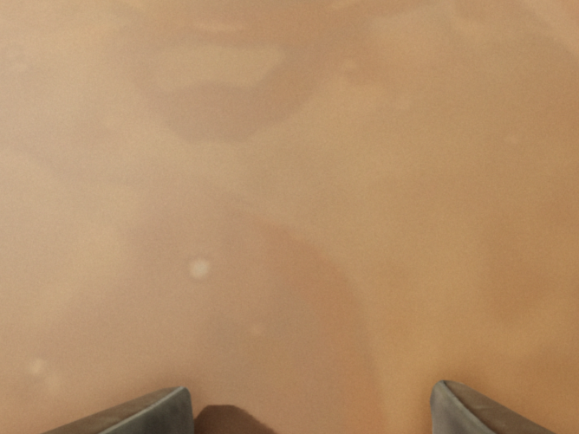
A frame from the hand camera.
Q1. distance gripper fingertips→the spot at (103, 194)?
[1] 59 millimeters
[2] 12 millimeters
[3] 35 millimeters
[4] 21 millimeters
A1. [1]

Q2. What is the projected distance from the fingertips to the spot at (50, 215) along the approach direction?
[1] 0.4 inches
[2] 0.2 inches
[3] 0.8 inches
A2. [3]

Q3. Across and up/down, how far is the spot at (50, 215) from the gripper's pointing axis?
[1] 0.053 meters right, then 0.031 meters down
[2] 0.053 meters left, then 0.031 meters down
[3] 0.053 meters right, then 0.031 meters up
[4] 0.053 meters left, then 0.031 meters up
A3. [4]

